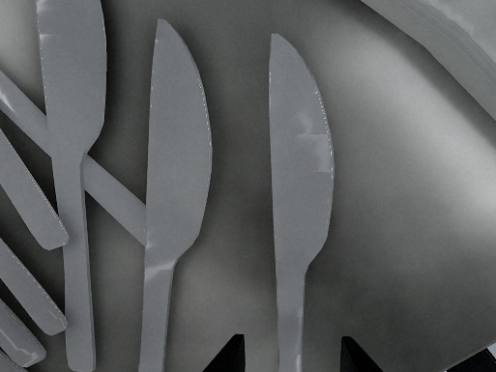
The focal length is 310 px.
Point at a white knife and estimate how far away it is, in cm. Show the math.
Location: (296, 240)
Edges: (273, 223), (329, 221)
Apparent size = √((329 − 273)² + (223 − 221)²) = 56 px
True size ≈ 1.8 cm
Distance from the camera = focal length × true size ÷ apparent size = 310 × 1.8 ÷ 56 = 10.0 cm
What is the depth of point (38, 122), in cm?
9.4
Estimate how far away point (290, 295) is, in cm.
10.9
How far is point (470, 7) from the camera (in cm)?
6.9
